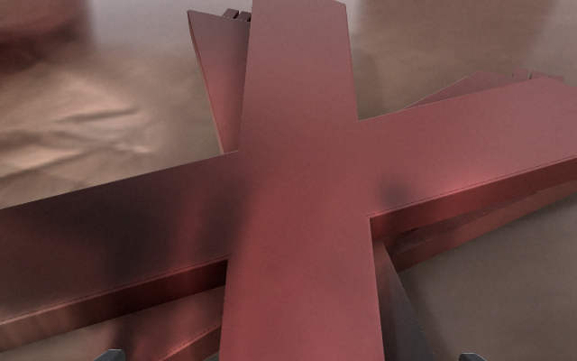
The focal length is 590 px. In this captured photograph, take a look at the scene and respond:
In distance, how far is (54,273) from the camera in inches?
5.39

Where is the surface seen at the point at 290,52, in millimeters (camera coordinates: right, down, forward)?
(1, -43, 196)

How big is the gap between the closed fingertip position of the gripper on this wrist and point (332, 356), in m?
0.015

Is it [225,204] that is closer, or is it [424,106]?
[225,204]

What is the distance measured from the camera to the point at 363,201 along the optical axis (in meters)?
0.152

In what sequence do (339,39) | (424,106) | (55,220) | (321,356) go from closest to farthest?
1. (321,356)
2. (55,220)
3. (424,106)
4. (339,39)

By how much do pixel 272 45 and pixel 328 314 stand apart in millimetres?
103

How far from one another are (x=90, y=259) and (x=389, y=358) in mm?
73

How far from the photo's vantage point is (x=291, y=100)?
0.589 feet

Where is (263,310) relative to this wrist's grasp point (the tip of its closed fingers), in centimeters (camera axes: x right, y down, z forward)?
(-0.6, -0.8, 2.0)

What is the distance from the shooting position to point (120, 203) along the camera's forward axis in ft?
0.496

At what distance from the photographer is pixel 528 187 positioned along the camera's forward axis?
0.166 m

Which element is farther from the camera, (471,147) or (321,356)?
(471,147)

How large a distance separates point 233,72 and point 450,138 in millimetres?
81

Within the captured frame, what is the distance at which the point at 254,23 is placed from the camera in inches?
8.19

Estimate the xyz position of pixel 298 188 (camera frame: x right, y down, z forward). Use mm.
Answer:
(3, 2, 155)

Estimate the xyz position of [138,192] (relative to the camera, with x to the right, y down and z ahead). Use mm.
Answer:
(-39, 3, 154)

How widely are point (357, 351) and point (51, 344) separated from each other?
0.071 meters

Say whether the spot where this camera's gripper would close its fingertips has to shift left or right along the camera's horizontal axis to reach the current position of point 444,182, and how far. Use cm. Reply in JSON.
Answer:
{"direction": "right", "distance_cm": 4.1}

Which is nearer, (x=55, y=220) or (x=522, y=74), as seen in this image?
(x=55, y=220)

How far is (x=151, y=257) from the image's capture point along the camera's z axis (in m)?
0.140

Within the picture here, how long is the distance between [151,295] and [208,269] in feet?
0.048

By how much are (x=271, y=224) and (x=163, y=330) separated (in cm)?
3.6

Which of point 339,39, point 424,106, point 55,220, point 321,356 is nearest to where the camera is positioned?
point 321,356

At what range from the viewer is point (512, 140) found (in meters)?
0.168

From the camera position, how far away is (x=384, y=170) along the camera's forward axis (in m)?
0.160
